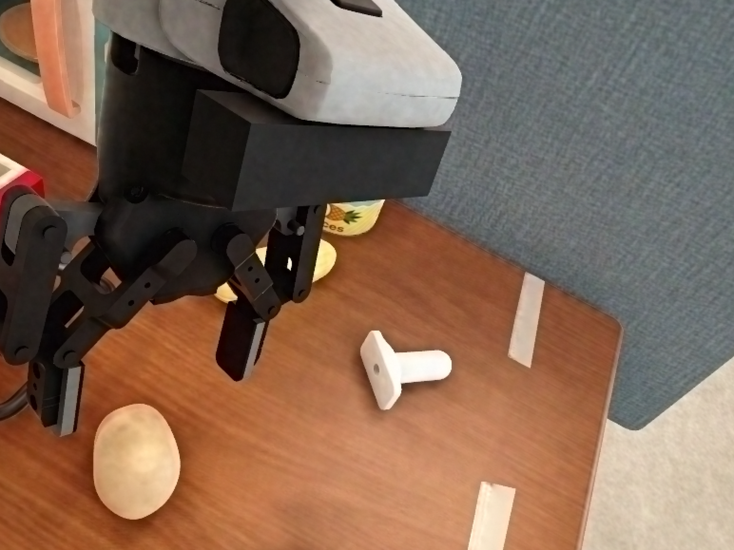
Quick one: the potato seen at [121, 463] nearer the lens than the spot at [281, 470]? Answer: yes
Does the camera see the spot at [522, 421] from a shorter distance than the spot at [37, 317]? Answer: no
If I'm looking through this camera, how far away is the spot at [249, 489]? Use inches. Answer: ~14.2 inches
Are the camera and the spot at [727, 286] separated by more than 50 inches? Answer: no
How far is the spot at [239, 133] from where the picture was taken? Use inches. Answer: ~6.9 inches
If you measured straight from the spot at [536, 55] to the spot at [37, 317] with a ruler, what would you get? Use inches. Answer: ~13.5 inches
